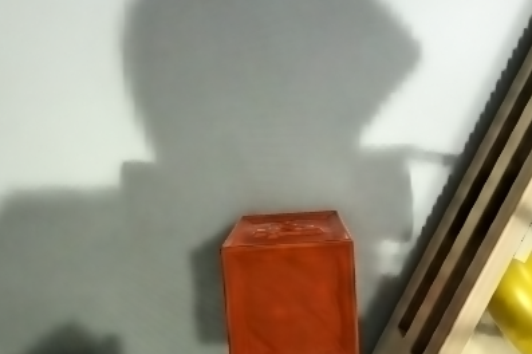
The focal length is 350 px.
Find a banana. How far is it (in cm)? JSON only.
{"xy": [523, 299], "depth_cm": 16.1}
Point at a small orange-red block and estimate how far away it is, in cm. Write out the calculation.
Position in the image: (271, 291)
Edge pixels: (224, 295), (356, 287)
Apparent size = √((356 - 224)² + (295 - 287)²) = 132 px
True size ≈ 5.4 cm
Distance = focal length × true size / apparent size = 350 × 5.4 / 132 = 14.3 cm
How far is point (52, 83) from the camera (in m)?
0.194
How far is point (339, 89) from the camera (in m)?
0.193
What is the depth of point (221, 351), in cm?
20.2
